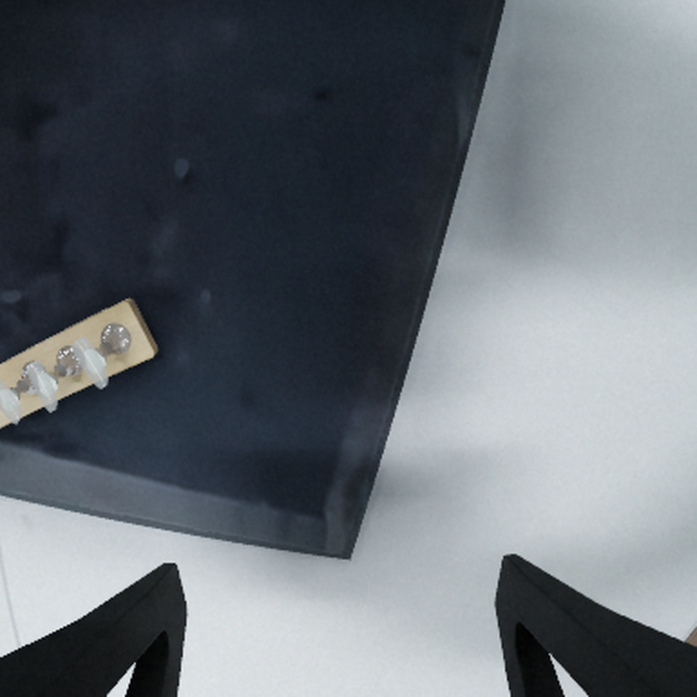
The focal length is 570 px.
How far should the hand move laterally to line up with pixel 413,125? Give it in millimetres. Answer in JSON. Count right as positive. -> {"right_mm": 26}
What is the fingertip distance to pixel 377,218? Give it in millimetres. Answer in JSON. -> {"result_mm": 133}
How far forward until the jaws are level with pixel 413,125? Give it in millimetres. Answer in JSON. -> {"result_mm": 115}
